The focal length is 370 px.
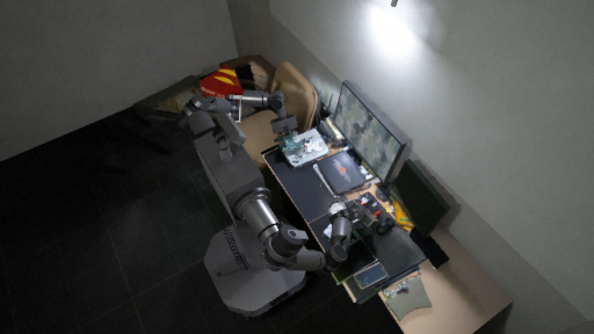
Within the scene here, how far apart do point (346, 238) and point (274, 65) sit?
6.498ft

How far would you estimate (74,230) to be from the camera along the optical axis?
2.928 meters

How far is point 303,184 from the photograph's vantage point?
2196 mm

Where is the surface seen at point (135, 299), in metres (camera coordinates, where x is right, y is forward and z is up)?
(-1.125, 2.599, -0.924)

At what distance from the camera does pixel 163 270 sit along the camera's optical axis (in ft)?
8.892

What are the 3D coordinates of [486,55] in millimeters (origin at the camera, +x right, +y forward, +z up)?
(651, 1283, 384)

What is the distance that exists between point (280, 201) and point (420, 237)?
131.5 centimetres

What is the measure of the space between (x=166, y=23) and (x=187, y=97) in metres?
0.664

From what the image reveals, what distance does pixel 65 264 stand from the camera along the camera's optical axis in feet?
9.076

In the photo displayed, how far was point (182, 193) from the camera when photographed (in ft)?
10.116

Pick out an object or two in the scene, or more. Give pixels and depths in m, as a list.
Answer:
- black closed laptop (335, 168): 2.207 m
- green laptop motherboard (298, 145): 2.247 m
- smartphone (363, 278): 1.854 m

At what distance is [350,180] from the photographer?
7.078 feet

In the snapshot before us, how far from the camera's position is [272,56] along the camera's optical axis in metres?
3.098

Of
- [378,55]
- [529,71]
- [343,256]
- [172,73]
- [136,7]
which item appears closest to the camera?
[529,71]

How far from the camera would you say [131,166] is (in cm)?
326.2

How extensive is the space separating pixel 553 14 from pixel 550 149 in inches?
17.13

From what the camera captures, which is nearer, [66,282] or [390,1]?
[390,1]

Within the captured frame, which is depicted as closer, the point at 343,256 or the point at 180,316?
the point at 343,256
